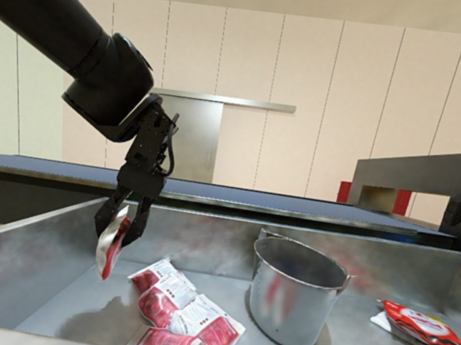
Longest side of the metal bucket — how long?
a) 39.3 cm
b) 27.3 cm
Answer: b) 27.3 cm
Need the farther of the packet near 107,252 and the metal bucket from the camera.
a) the packet
b) the metal bucket
Answer: b) the metal bucket
